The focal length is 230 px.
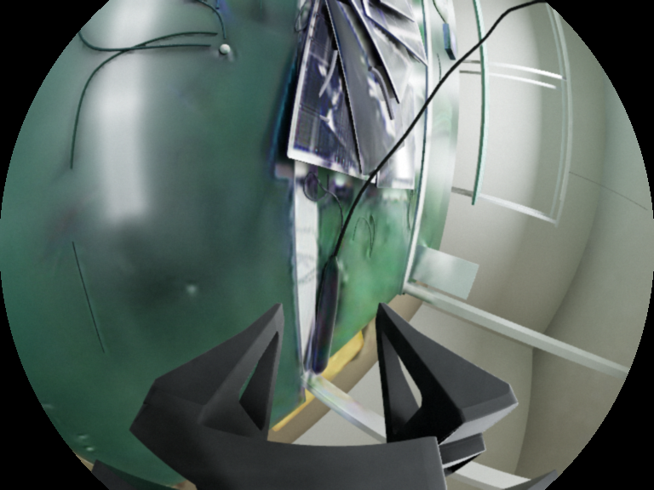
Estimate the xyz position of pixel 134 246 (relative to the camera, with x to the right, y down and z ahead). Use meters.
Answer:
(-0.146, 0.001, 0.127)

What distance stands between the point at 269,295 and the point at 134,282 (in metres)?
0.153

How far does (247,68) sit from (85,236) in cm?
18.7

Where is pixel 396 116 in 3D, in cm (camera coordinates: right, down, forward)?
(11.4, -21.1, 31.9)

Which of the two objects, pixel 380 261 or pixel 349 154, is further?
pixel 380 261

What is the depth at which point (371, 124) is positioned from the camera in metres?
0.259

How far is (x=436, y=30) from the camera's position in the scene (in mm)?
402

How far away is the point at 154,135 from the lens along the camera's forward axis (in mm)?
116

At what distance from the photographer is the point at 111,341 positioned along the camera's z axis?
0.390 ft

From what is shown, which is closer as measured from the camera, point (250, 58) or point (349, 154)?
point (250, 58)

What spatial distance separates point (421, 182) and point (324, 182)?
370mm

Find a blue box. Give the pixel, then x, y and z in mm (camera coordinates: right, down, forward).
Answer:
(447,40), at (400, -679, 450)

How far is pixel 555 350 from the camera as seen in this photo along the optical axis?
1.154ft

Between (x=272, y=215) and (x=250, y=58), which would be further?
(x=272, y=215)

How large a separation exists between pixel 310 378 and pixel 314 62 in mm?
470

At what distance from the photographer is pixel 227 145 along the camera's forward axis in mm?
164

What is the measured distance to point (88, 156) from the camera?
0.267 feet

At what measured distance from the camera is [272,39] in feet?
0.484
